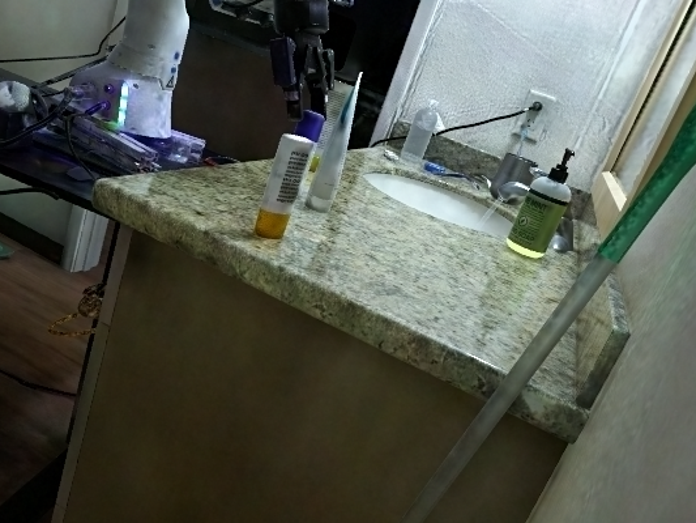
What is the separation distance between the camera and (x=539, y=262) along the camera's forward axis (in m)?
1.07

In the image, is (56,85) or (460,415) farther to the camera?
(56,85)

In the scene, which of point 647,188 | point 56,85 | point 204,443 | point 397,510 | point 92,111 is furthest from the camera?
point 56,85

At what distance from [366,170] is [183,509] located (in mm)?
791

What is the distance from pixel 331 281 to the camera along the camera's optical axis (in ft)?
2.15

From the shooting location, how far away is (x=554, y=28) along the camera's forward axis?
160.9 cm

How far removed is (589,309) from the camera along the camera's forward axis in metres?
0.76

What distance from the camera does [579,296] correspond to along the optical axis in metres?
0.53

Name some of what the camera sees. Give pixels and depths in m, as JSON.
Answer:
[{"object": "white bottle", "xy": [299, 148], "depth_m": 0.678}, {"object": "vertical panel", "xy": [124, 241], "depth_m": 0.735}, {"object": "green soap bottle", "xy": [524, 232], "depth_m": 1.059}]

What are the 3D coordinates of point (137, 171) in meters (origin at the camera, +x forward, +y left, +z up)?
(1.104, 0.368, 0.156)

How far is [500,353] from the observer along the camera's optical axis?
631mm

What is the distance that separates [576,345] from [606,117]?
1.07 m

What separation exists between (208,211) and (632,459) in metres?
0.51

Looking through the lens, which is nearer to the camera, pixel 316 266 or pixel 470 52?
pixel 316 266

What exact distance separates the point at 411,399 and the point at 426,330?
80 millimetres

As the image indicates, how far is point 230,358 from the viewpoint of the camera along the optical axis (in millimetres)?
717

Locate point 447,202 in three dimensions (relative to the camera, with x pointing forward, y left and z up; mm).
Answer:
(1536, -238, 142)

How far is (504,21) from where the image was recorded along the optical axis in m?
1.65
